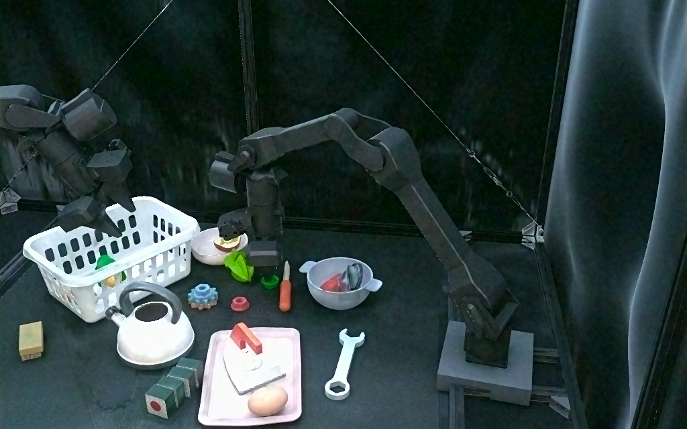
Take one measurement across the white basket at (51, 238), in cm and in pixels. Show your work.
Actual size ≈ 28.2 cm
Edge pixels: (47, 287), (189, 216)
Apparent size = √((189 - 47)² + (287 - 216)²) = 159 px
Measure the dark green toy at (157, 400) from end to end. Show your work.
Actual size ≈ 4.9 cm
Edge pixels: (145, 396), (176, 406)
Apparent size = √((176 - 145)² + (406 - 396)²) = 33 px
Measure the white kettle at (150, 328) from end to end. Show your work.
Actual size ≈ 14.5 cm
Edge pixels: (135, 281), (164, 367)
Apparent size = √((164 - 135)² + (367 - 281)²) = 91 px
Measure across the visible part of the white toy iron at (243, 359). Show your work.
Actual size ≈ 6.8 cm
Edge pixels: (226, 371), (263, 348)
Apparent size = √((263 - 226)² + (371 - 348)²) = 44 px
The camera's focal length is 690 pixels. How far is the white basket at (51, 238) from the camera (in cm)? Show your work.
Distance from the camera = focal length × actual size / apparent size = 690 × 28.2 / 159 = 122.4 cm
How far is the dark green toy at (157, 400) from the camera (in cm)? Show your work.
Distance from the camera = focal length × actual size / apparent size = 690 × 4.9 / 33 = 102.5 cm
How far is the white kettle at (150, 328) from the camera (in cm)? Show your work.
Distance from the camera = focal length × actual size / apparent size = 690 × 14.5 / 91 = 109.9 cm
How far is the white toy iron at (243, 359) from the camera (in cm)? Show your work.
Distance from the camera = focal length × actual size / apparent size = 690 × 6.8 / 44 = 106.6 cm
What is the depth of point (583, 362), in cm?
122.6
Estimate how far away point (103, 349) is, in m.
1.151
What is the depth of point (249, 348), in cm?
110.8
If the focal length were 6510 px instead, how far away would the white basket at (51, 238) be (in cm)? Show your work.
Distance from the camera = focal length × actual size / apparent size = 6510 × 28.2 / 159 = 1154.6 cm
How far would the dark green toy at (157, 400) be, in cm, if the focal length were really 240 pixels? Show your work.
Distance from the camera = focal length × actual size / apparent size = 240 × 4.9 / 33 = 35.6 cm
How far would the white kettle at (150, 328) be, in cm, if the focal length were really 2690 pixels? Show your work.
Distance from the camera = focal length × actual size / apparent size = 2690 × 14.5 / 91 = 428.6 cm
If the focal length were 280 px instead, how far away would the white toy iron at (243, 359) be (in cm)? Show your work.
Distance from the camera = focal length × actual size / apparent size = 280 × 6.8 / 44 = 43.3 cm
